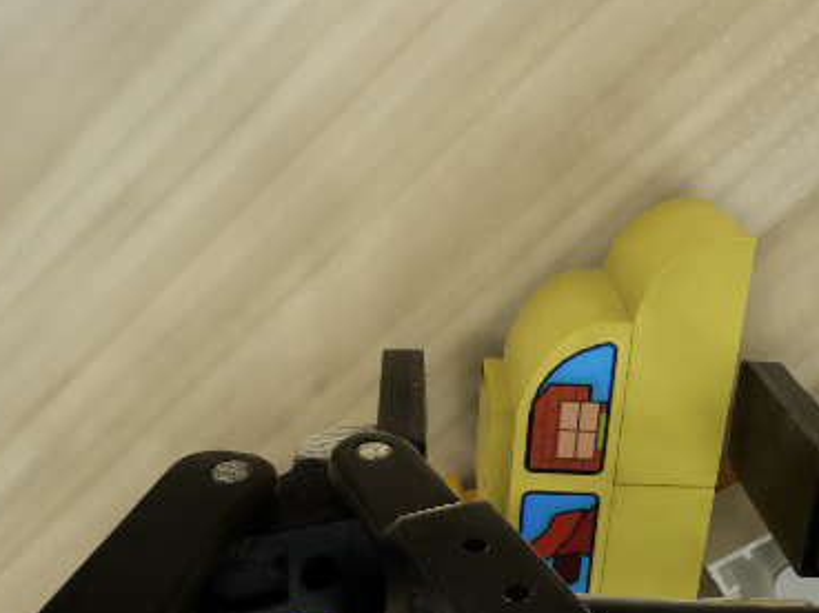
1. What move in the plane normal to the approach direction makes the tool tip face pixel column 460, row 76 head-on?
Needs 22 millimetres left and 57 millimetres up to point at pixel column 460, row 76.
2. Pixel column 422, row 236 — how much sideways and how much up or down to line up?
Approximately 30 millimetres left and 26 millimetres up.
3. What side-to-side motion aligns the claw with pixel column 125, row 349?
Just about 93 millimetres left.
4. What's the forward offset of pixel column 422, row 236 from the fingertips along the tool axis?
That'd be 22 millimetres.
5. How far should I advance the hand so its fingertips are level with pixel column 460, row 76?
About 22 millimetres, forward only.
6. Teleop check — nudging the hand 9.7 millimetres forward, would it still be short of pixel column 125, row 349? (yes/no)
yes
